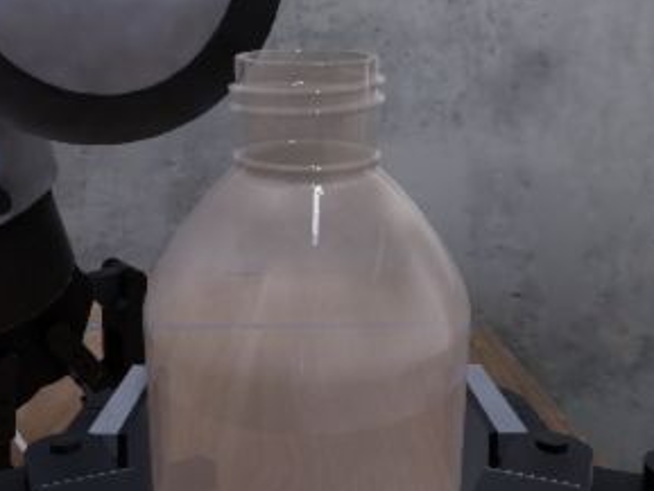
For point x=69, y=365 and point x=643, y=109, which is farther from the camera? Point x=643, y=109
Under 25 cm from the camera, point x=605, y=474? Yes
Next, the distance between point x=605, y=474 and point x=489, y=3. About 86.2 cm
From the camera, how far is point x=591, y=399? About 99.2 cm
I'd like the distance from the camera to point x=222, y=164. About 92.8 cm
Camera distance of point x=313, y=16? About 90.1 cm
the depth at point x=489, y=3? About 90.4 cm
